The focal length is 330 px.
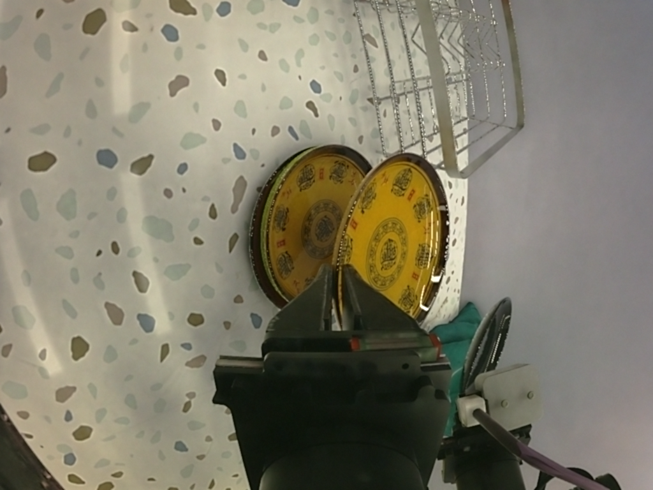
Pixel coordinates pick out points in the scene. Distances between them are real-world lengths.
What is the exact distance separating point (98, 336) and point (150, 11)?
233 mm

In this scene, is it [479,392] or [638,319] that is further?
[638,319]

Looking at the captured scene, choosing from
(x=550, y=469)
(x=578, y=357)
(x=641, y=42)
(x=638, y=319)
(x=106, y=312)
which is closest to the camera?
(x=550, y=469)

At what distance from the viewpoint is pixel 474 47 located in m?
0.510

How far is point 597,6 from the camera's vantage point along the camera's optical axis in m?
0.319

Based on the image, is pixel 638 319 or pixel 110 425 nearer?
pixel 110 425

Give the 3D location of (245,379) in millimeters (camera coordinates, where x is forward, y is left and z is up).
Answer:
(100, 26, -43)

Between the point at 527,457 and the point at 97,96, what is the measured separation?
312mm

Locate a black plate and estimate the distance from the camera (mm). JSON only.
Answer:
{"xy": [483, 342], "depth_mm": 373}

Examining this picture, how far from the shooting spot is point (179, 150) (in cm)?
21.7

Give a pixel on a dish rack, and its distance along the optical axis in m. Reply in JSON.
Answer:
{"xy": [434, 69], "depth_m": 0.241}

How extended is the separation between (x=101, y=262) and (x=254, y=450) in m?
0.165

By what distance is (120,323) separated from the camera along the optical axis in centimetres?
20.5

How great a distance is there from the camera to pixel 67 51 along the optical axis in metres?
0.142

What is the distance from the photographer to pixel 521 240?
559 millimetres

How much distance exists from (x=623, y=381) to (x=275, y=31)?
803 millimetres

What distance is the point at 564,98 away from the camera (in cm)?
42.8

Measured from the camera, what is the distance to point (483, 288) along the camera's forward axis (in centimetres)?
64.3

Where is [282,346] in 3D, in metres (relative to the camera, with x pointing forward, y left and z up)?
(0.111, 0.015, -0.035)
